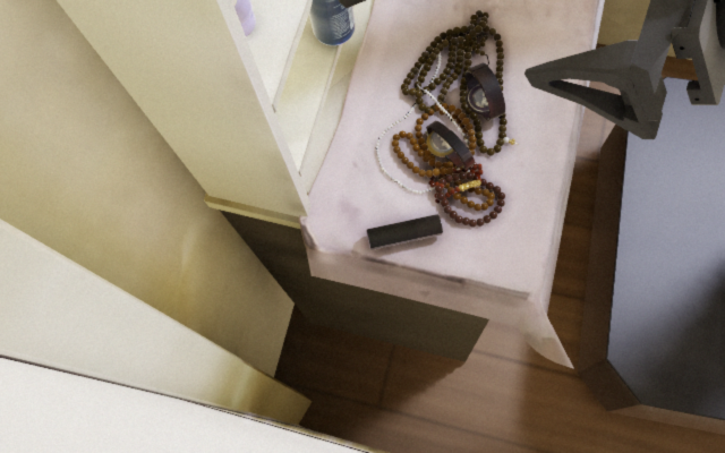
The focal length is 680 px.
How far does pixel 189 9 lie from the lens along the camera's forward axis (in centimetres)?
37.9

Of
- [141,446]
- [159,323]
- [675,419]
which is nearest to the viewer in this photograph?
[141,446]

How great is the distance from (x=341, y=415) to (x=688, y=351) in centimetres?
64.8

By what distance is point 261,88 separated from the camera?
468 mm

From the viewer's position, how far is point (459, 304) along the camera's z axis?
722 millimetres

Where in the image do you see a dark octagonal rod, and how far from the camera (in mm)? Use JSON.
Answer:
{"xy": [431, 227], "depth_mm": 673}

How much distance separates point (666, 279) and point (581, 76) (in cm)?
89.1

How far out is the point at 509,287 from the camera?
675 millimetres

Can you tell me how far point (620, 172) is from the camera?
1244 millimetres

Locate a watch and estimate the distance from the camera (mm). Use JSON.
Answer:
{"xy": [443, 136], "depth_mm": 690}

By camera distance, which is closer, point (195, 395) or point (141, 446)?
point (141, 446)

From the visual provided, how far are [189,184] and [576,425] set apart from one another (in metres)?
0.942

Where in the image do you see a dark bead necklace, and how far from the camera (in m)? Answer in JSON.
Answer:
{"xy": [434, 46], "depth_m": 0.755}

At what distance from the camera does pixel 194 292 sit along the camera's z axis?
0.832 m

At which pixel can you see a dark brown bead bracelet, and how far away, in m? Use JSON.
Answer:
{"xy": [440, 196], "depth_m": 0.694}

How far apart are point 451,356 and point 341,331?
0.761 ft

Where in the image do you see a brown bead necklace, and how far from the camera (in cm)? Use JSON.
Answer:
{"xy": [423, 153], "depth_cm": 71.2}

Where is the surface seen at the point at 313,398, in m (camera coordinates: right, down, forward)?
(-0.099, 0.346, 1.378)

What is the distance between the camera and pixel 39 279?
1.142 ft

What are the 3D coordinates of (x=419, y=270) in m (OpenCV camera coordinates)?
(0.057, 0.044, 0.685)

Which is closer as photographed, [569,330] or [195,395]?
[195,395]

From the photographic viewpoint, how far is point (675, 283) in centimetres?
115.3
